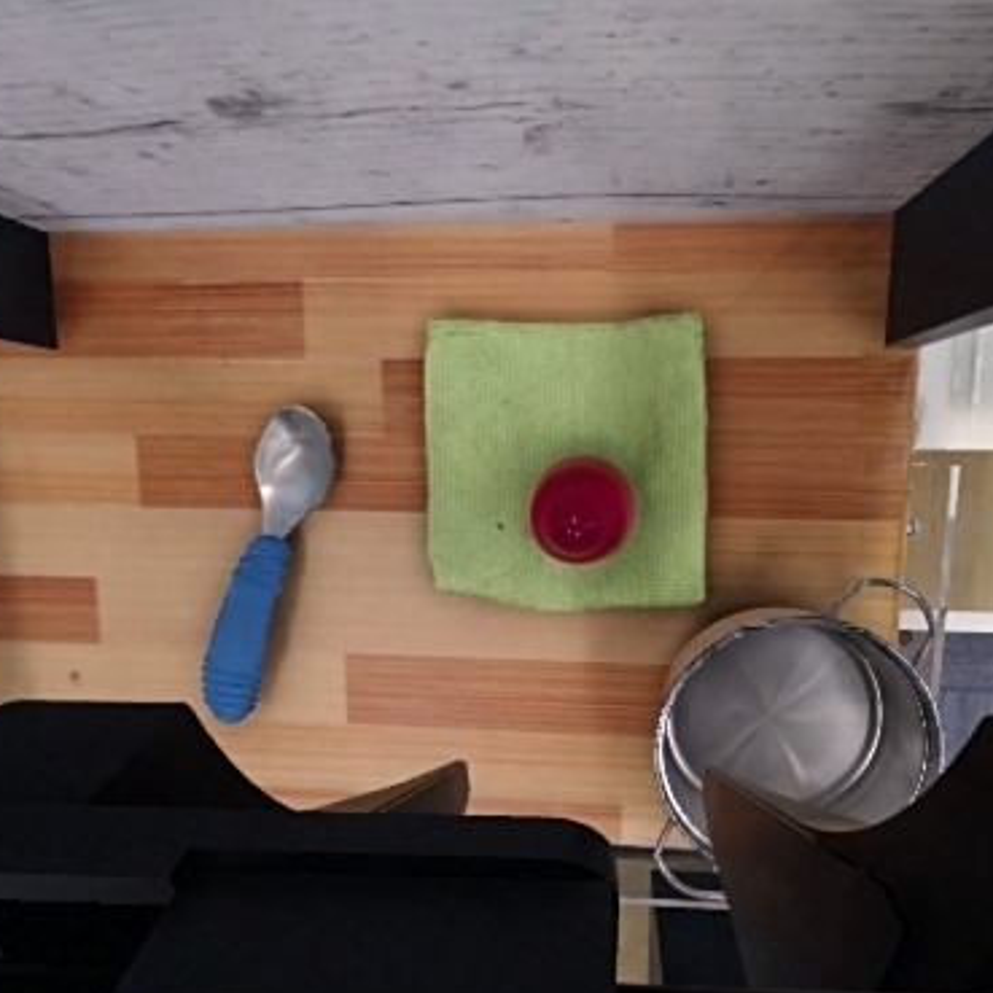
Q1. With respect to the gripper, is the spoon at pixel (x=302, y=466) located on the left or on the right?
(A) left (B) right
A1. A

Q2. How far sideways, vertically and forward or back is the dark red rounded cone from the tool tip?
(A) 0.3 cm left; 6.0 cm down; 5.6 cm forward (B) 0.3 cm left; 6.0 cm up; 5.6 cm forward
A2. B

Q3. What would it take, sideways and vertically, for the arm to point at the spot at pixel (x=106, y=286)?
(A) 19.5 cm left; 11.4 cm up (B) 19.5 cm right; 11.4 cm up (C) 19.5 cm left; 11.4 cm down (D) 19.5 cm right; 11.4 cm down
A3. A

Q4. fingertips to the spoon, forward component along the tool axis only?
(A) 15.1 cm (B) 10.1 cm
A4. B

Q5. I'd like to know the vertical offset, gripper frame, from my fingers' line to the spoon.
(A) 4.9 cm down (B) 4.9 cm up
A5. B

